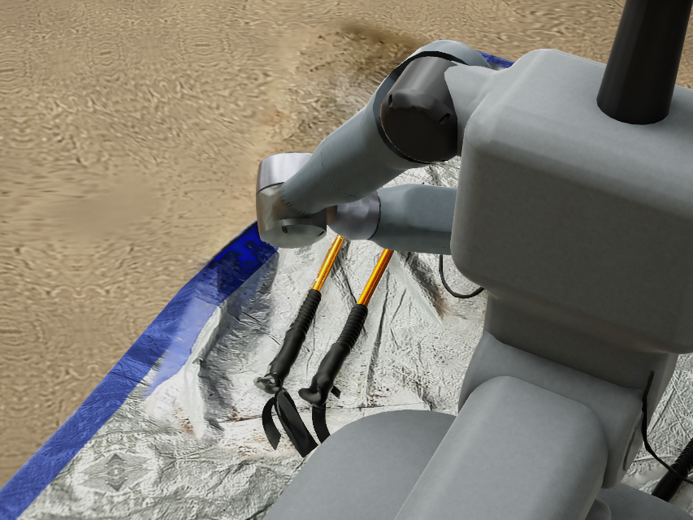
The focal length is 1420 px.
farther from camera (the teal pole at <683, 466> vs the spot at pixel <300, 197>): teal pole at <683, 466>
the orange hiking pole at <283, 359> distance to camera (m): 2.2
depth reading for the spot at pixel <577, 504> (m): 1.5
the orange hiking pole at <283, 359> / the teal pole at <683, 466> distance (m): 0.6
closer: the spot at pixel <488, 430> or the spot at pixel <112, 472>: spot at pixel <488, 430>
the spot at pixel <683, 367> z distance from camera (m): 2.3
